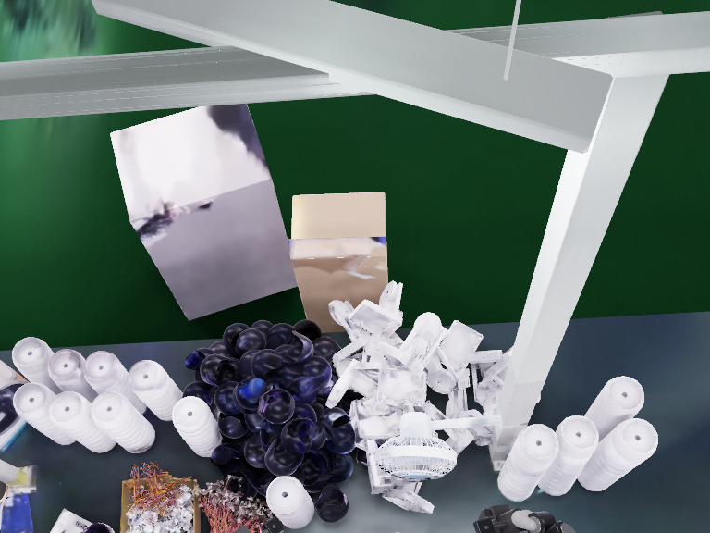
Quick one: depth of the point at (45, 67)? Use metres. 0.89 meters or so.
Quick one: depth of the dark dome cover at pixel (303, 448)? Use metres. 2.23 meters or so.
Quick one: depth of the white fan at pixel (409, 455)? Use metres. 1.99 meters or so.
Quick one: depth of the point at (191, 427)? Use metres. 2.23 meters or so.
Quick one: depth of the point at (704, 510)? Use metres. 2.34 meters or so.
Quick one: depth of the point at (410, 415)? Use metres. 2.10 meters or so.
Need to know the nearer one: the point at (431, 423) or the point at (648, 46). The nearer one is the point at (648, 46).
